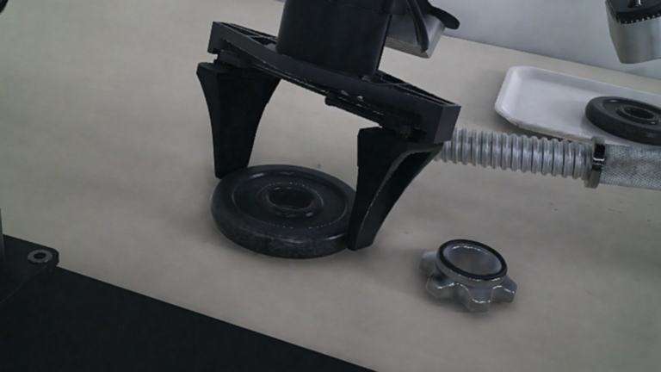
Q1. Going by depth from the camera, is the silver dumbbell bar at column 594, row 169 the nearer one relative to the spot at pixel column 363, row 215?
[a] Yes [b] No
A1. b

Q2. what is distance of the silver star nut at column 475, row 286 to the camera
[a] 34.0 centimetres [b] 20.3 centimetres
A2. a

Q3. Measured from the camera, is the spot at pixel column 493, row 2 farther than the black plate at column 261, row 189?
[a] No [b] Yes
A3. b

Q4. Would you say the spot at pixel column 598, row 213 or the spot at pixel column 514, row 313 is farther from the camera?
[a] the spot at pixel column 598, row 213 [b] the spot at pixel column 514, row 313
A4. a

